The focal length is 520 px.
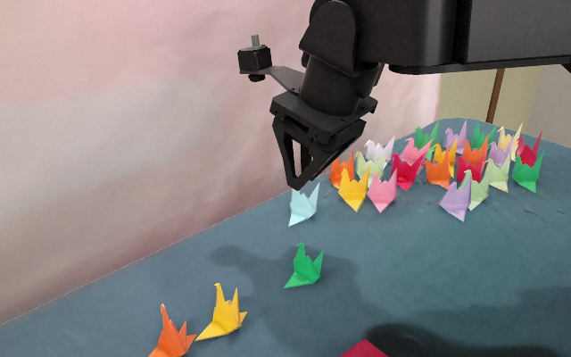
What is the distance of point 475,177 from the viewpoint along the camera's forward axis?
2.391 feet

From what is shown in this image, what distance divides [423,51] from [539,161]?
0.407m

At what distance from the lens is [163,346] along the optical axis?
447 millimetres

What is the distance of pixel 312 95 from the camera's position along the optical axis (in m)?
0.472

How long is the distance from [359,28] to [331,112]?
0.082 meters

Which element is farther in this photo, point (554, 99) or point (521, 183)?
point (554, 99)

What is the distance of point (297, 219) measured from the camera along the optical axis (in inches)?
24.90

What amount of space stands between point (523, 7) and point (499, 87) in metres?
1.467

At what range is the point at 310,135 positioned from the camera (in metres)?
0.461

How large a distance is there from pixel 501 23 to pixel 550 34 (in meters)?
0.044

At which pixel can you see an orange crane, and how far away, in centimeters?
(182, 342), 43.4 centimeters

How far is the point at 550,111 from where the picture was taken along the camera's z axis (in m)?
2.040

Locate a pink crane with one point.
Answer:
[384, 188]

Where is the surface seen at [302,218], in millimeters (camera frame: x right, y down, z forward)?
(21, 48, 635)

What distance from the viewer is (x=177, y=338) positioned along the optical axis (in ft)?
1.440

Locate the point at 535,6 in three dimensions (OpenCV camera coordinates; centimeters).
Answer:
(19.1, -13.1, 40.0)

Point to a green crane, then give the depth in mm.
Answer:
(527, 176), 728 mm

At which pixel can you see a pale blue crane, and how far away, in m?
[306,204], 0.638 m

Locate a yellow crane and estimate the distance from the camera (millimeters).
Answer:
(227, 323), 468 millimeters

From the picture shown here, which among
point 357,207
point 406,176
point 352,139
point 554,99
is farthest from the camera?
point 554,99

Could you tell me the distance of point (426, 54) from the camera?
40.4 centimetres

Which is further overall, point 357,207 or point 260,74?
point 357,207
